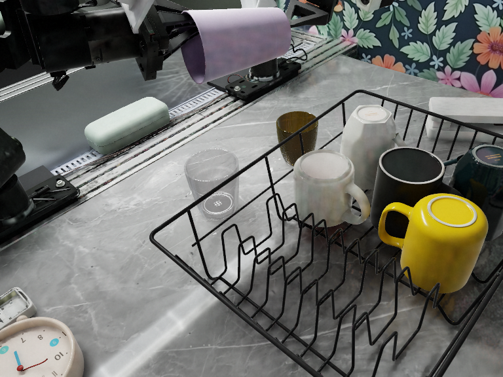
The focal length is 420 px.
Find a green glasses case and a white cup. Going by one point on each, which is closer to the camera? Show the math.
Green glasses case: at (124, 119), depth: about 83.9 cm
White cup: at (333, 173), depth: about 57.4 cm
Compare the depths: 57.4 < 83.9
Closer: white cup
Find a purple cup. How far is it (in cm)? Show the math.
Pixel: (247, 33)
Edges: (234, 8), (237, 71)
Span in pixels = sqrt((237 - 234)^2 + (71 - 8)^2) = 63 px
True span: about 7.4 cm
Distance = focal length * true span / span in pixels = 420 * 7.4 / 63 = 49.3 cm
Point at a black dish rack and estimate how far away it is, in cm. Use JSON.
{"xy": [454, 350], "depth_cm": 36.5}
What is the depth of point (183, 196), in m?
0.73
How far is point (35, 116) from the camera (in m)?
0.98
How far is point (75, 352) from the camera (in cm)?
48.0
